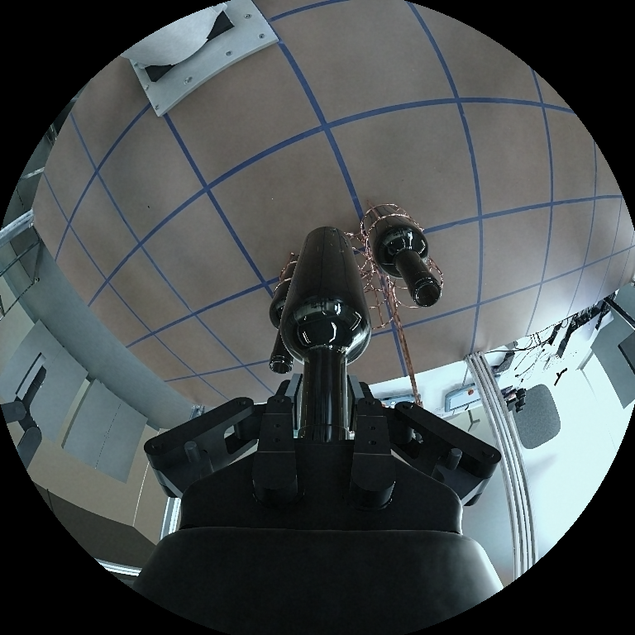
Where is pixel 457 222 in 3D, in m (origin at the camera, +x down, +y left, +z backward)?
(-0.189, -0.277, -0.361)

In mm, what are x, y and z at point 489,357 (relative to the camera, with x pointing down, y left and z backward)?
(172, -740, -767)

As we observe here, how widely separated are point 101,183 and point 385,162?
63.0 centimetres

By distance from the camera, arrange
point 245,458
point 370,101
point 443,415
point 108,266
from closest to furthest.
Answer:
1. point 245,458
2. point 370,101
3. point 108,266
4. point 443,415

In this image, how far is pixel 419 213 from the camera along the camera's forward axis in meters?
0.362

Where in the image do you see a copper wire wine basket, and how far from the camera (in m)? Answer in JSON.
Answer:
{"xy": [371, 261], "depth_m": 0.314}

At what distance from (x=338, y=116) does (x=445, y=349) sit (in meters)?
0.649

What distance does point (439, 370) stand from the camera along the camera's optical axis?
0.818m

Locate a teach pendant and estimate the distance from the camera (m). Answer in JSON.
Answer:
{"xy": [465, 398], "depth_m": 0.940}

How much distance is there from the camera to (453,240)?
0.388 metres

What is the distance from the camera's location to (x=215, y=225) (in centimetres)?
39.3

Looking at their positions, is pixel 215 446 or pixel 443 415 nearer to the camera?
pixel 215 446

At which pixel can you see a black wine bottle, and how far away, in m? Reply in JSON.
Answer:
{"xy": [311, 331], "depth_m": 0.146}

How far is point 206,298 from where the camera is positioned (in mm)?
517

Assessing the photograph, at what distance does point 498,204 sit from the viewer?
0.319m

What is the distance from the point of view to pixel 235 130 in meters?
0.272

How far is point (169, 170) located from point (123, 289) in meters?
0.407

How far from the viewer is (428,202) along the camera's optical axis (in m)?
0.345

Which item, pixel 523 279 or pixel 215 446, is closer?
pixel 215 446

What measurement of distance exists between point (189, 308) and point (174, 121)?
0.456 m
